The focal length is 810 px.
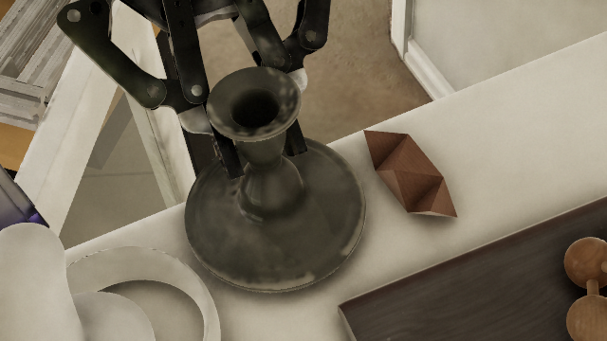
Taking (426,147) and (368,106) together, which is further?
(368,106)

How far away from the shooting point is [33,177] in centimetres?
64.3

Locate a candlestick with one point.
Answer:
(242, 222)

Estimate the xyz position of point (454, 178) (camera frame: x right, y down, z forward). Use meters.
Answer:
(0.082, 0.004, 0.438)

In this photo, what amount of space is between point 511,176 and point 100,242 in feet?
0.73

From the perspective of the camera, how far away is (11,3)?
105.1 centimetres

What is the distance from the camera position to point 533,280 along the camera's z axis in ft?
1.25

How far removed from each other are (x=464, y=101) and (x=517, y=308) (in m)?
0.14

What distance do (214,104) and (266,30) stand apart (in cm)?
4.4

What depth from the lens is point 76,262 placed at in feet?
1.27

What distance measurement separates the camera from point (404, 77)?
209.7cm

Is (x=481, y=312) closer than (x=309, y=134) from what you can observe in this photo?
Yes

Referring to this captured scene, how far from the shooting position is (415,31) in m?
2.04

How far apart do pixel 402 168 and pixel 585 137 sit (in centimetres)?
11.1

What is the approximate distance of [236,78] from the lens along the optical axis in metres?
0.36

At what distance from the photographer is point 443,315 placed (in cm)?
38.1

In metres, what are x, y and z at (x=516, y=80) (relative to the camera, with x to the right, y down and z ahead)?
(0.126, -0.054, 0.477)

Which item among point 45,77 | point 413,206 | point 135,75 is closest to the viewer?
point 135,75
